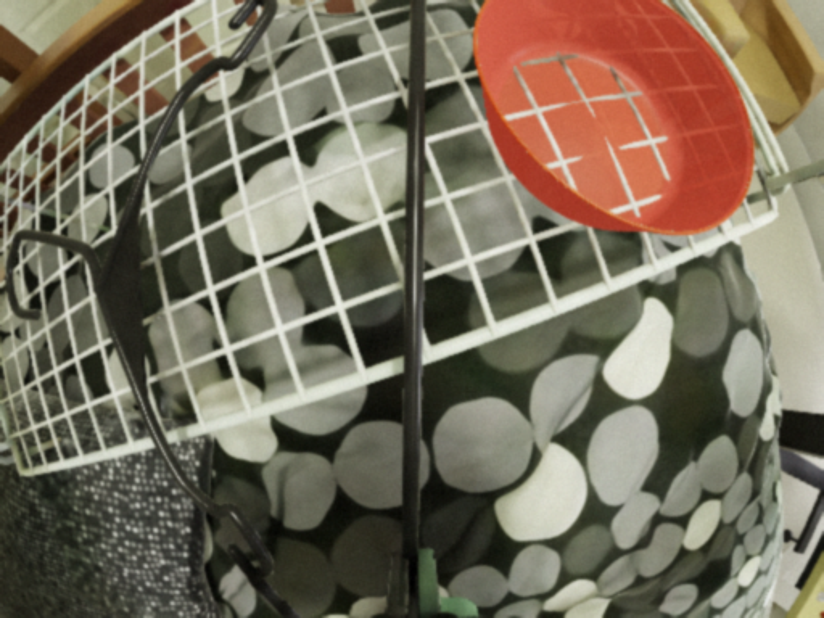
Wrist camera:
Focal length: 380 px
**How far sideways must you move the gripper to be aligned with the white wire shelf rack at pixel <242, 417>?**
7.4 cm left to line up with the white wire shelf rack at pixel <242, 417>.

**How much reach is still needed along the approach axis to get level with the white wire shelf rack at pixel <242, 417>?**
2.1 cm more.

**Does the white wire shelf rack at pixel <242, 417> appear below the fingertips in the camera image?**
No.

